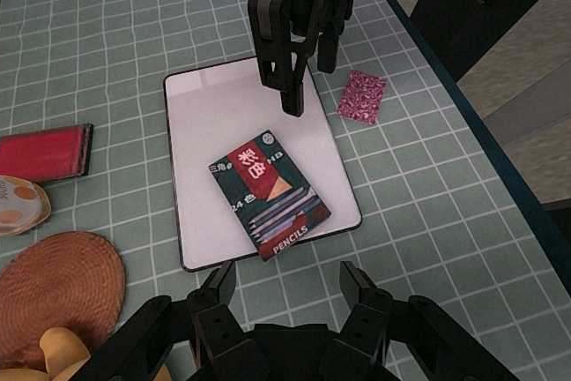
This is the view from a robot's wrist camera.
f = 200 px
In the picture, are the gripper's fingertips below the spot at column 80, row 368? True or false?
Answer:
false
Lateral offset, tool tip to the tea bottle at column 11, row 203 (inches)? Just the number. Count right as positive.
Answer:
-11.8
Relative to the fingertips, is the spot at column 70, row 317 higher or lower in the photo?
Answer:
lower
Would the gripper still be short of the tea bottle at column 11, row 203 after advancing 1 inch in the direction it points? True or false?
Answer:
true
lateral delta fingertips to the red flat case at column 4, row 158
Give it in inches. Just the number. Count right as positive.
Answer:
-15.1
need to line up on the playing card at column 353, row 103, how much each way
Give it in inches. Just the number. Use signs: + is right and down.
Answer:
+3.9, -6.8
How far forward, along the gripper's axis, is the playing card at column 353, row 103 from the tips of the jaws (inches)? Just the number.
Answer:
6.3
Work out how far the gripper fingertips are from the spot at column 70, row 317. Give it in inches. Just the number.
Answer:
10.1
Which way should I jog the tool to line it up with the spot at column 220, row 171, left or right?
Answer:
left
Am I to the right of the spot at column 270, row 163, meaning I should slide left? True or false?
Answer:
true
